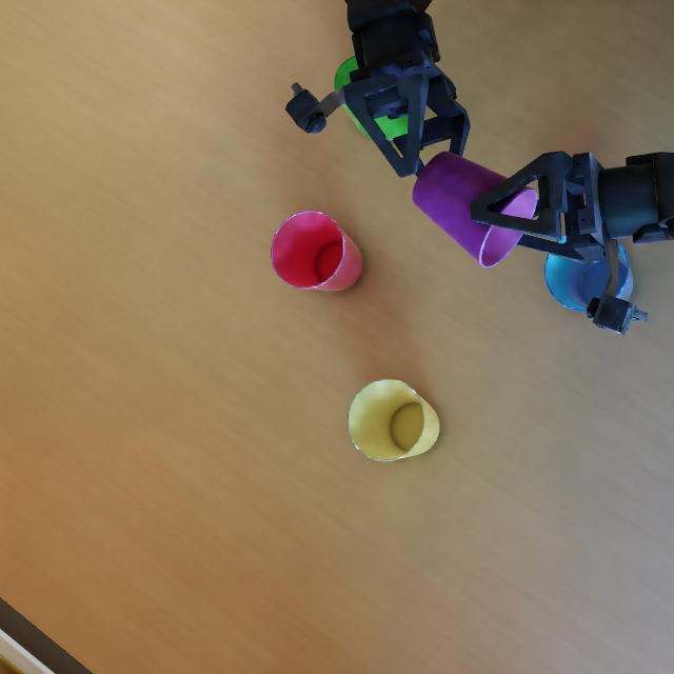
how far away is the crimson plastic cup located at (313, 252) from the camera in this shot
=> 1.63 m
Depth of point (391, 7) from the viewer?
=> 1.37 m
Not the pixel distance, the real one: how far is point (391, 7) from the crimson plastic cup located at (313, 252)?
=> 0.33 m
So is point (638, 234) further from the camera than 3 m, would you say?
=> no
